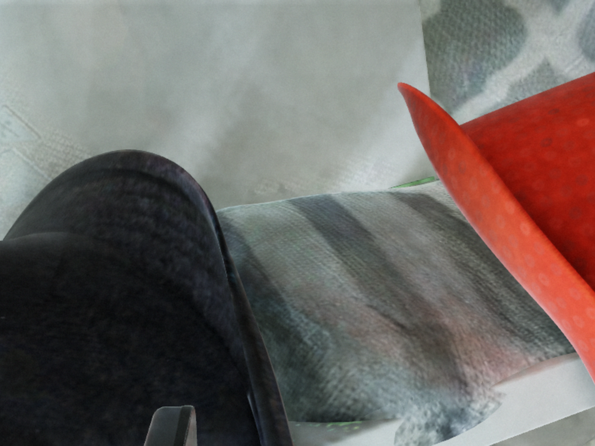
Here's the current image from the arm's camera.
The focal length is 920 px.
closer to camera: the spot at column 284, row 245 or the spot at column 410, row 375?
the spot at column 410, row 375

Depth estimate for the spot at column 4, row 89, please.
44.8 cm

Do you think the spot at column 27, row 361 or the spot at column 357, row 324 is closer to the camera?
the spot at column 27, row 361

What's the z-distance of the spot at column 291, row 162 from the camera?
51.2 cm

So is the spot at column 530, row 250 further from the camera than 50 cm, would you say? Return a boolean.
false

From the spot at column 27, row 361, how far is the spot at column 4, row 89?
22.7 cm

How far off is the spot at column 410, row 375 from the spot at column 530, row 250?
5.3 cm

